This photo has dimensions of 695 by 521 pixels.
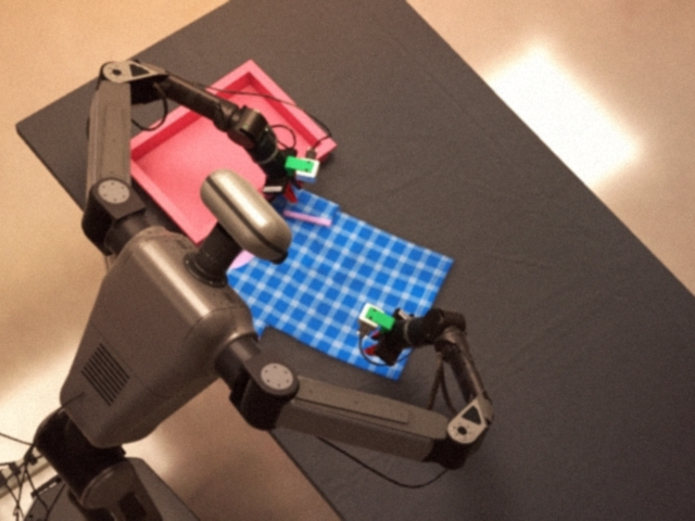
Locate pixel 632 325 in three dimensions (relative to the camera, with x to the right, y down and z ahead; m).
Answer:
(0.588, 0.133, 4.378)

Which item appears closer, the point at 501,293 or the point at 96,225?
the point at 96,225

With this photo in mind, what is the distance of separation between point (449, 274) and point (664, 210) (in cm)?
134.5

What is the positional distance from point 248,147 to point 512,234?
2.020ft

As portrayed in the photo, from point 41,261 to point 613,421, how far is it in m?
1.865

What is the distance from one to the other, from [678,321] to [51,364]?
175.0 centimetres

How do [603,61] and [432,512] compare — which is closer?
[432,512]

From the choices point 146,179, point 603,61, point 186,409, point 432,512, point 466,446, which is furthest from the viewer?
point 603,61

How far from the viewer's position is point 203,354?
12.469 feet

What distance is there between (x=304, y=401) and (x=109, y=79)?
0.840 m

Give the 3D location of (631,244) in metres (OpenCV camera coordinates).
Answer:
(0.599, -0.033, 4.477)

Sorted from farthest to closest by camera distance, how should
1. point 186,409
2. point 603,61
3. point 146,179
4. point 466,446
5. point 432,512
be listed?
point 603,61, point 186,409, point 146,179, point 432,512, point 466,446

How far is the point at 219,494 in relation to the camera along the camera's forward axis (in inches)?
204.50

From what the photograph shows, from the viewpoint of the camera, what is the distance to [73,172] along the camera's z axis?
4.564 meters

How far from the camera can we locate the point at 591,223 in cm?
450.4

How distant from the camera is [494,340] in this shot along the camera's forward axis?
14.301 ft

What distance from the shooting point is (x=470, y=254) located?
4463mm

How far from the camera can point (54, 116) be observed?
463.8cm

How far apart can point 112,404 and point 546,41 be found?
94.24 inches

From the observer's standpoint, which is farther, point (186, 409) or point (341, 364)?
point (186, 409)

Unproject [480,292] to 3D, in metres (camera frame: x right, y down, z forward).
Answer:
(0.277, 0.067, 4.416)

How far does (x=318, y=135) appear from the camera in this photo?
14.924 ft

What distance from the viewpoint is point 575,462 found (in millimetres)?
4219
